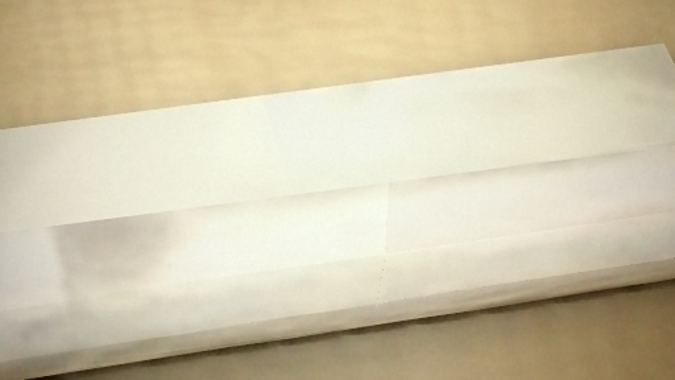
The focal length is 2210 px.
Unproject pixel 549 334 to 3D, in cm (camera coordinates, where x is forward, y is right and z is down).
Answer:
(57.7, 5.5, 3.8)

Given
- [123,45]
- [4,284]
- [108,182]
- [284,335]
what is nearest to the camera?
[4,284]

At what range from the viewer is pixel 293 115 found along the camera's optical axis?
62.4 centimetres

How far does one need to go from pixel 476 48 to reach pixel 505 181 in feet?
0.463

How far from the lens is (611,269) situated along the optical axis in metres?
0.556

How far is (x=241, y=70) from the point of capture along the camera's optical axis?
0.645m

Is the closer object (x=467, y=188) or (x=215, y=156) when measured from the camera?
(x=467, y=188)

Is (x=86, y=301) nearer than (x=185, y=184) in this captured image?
Yes

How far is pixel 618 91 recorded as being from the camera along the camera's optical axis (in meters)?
0.645

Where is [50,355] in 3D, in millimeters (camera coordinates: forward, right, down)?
(521, -67, 39)

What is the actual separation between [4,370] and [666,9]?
0.854 feet

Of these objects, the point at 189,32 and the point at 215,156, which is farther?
the point at 189,32

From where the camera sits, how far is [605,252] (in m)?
0.549

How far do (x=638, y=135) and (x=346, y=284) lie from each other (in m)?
0.139

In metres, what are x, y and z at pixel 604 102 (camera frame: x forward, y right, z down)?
(0.641, 0.077, -0.025)

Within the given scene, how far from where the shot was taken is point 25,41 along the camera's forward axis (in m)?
0.647

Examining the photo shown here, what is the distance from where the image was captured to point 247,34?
657mm

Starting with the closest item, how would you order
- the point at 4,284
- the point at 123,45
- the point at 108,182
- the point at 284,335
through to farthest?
the point at 4,284, the point at 284,335, the point at 108,182, the point at 123,45

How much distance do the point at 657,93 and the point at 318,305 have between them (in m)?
0.159

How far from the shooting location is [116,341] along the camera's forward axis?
1.715 feet

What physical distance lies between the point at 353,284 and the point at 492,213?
0.037 metres

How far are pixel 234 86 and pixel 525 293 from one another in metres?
0.126

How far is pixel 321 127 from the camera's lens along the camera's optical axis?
622mm
